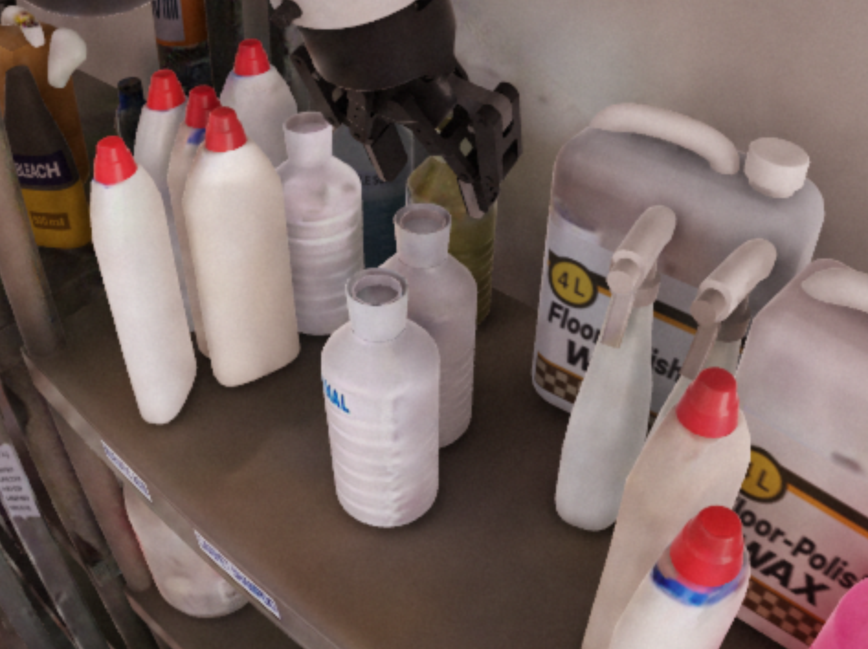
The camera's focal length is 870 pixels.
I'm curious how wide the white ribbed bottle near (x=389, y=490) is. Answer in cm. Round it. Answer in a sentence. My estimate is 8 centimeters.
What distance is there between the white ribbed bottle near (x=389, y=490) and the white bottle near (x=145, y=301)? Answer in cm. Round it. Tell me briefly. 25 centimeters
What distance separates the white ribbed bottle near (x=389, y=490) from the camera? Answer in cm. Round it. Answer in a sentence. It's about 64 centimeters away.
